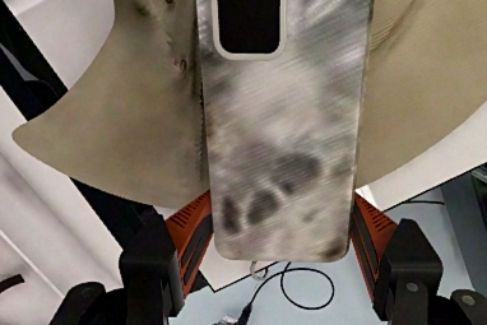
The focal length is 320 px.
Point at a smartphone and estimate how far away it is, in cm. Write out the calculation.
Location: (296, 94)
Edge pixels: (204, 105), (363, 107)
Size in the image = sqrt((363 - 204)**2 + (107 - 105)**2) = 159 px
Actual size ~ 7.9 cm
Depth = focal length * actual size / size in the image = 320 * 7.9 / 159 = 15.9 cm
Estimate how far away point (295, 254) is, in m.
0.190
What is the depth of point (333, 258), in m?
0.190
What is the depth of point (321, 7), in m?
0.143
